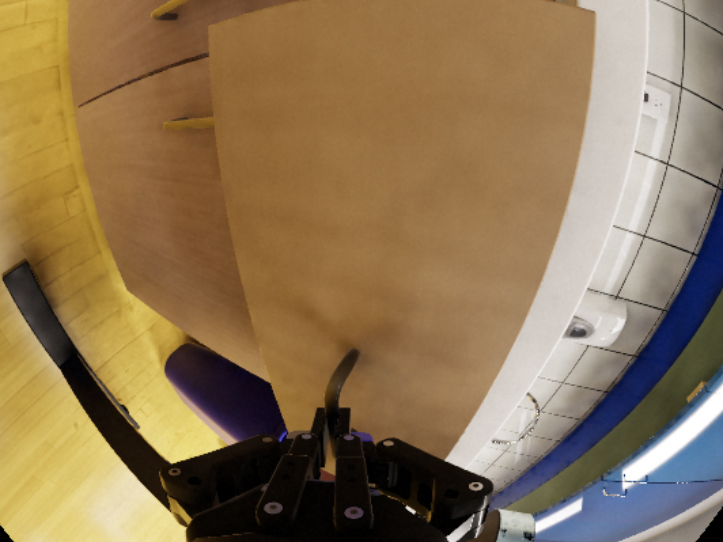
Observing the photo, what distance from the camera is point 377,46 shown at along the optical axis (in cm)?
8.2

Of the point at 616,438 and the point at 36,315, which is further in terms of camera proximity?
the point at 616,438

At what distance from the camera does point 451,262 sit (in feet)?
0.373

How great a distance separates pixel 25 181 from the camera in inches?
13.39

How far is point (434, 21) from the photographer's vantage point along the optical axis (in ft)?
0.230

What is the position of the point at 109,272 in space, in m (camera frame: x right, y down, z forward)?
(-0.652, 0.014, 0.611)

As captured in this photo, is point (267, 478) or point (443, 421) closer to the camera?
point (267, 478)

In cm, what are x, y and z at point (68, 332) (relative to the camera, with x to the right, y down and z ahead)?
(-73.0, 16.9, 51.4)

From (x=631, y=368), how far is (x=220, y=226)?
1.243 metres

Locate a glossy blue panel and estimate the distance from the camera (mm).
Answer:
(560, 531), 881 mm

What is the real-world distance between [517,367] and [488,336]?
0.306 ft

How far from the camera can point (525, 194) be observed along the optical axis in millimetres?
89

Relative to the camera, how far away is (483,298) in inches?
4.55

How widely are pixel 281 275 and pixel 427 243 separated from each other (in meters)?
0.082

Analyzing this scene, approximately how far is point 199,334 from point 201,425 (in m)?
0.897

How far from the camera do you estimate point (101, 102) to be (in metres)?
0.293

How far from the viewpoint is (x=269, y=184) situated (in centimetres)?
13.1

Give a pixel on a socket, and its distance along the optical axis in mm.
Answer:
(662, 95), 379 mm

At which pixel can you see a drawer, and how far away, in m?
[404,313], 0.137 m

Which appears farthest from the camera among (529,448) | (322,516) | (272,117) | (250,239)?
(529,448)
